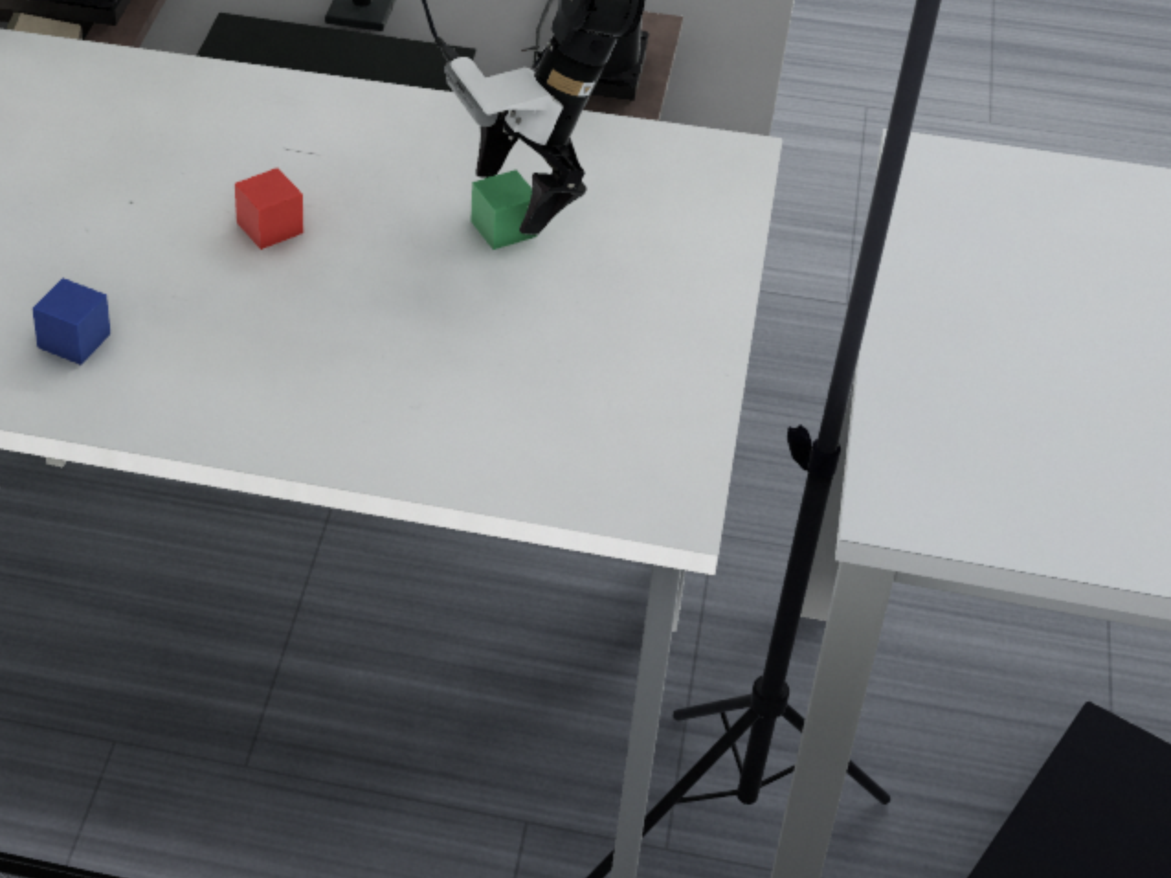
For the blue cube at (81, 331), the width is eight centimetres.
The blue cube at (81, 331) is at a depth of two hundred one centimetres.
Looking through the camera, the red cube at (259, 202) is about two hundred thirteen centimetres away.
